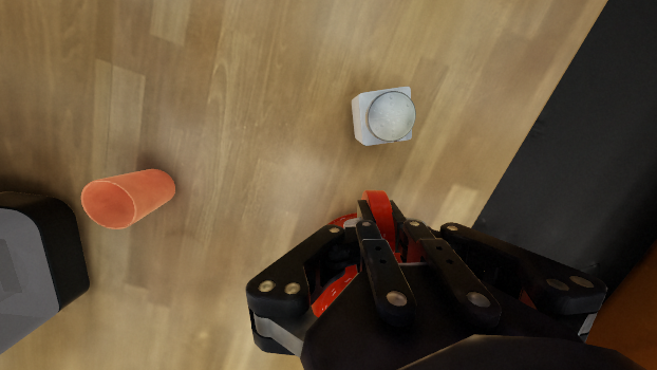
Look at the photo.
[request] Tell me the distance between the camera and the black coffee machine at [55, 221]. (Unit: millimeters)
[reply] 209 millimetres.
[request] How much distance separates the camera from the orange cup at [121, 192] (millimeters)?
[reply] 197 millimetres.
[request] Determine whether the spot at pixel [312, 226] is located at a distance greater than 600 millimetres from the camera. Return a boolean.
[reply] False
[request] Is the spot at pixel [208, 319] more in the foreground than the white container at [392, 119]? Return a boolean.
[reply] False
[request] Checking: how far is the spot at pixel [445, 185] from my camera right now (millimeters)?
[reply] 219 millimetres.
[request] What is the distance between the camera and the spot at pixel [163, 123] (millimeters)?
[reply] 202 millimetres.
[request] I'd like the distance from the camera to the spot at pixel [424, 128]. (Unit: millimeters)
[reply] 203 millimetres.
[request] Would you say the spot at pixel [607, 294] or the spot at pixel [507, 32] is farther from the camera?
[reply] The spot at pixel [607, 294].
